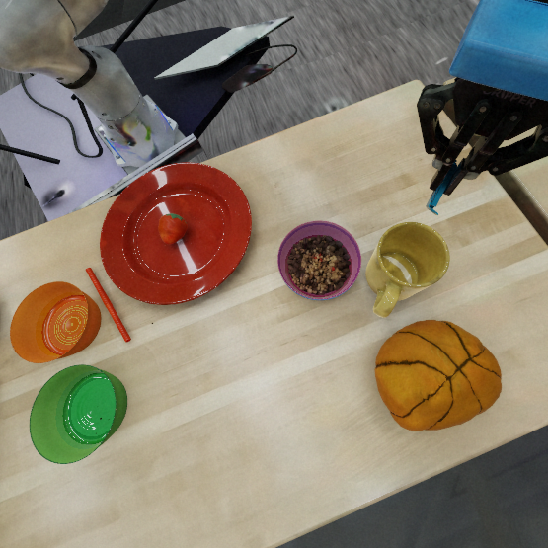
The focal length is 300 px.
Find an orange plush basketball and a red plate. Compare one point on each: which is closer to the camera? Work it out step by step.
Orange plush basketball: pixel (457, 383), depth ≈ 31.0 cm
Red plate: pixel (139, 247), depth ≈ 51.3 cm
Comparison: 31.0 < 51.3
Closer: orange plush basketball
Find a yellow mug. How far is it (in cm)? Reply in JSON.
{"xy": [398, 256], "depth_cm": 46.4}
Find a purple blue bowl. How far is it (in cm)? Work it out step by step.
Pixel: (348, 238)
Edges: (277, 259), (361, 259)
Size in pixels = 361 - 277 = 84 px
Actual size ≈ 12.1 cm
Depth = focal length × actual size / size in pixels = 300 × 12.1 / 84 = 43.2 cm
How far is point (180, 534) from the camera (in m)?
0.383
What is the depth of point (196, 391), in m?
0.435
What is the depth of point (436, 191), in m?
0.344
